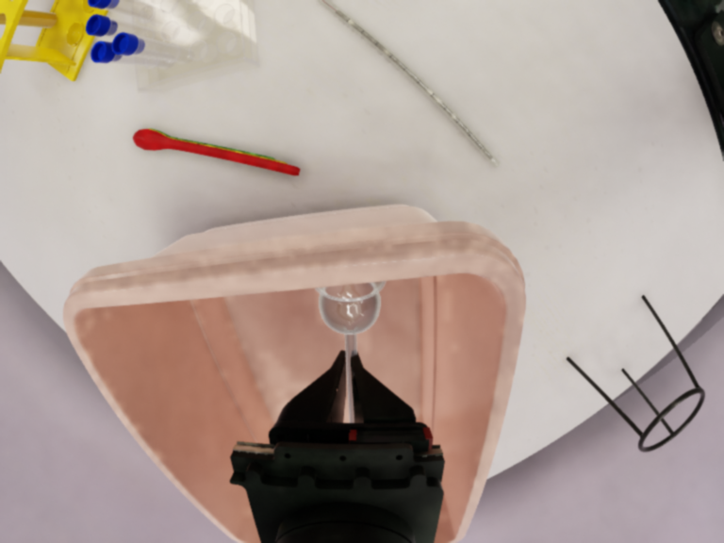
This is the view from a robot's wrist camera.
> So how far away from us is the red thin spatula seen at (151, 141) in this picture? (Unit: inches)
8.3 inches
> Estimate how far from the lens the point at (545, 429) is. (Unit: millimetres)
373 millimetres
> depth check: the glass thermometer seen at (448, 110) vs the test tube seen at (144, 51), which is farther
The glass thermometer
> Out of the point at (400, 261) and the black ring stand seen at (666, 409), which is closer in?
The point at (400, 261)
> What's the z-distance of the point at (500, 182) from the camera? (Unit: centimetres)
23.5 centimetres
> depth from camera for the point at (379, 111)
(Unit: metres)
0.215 metres
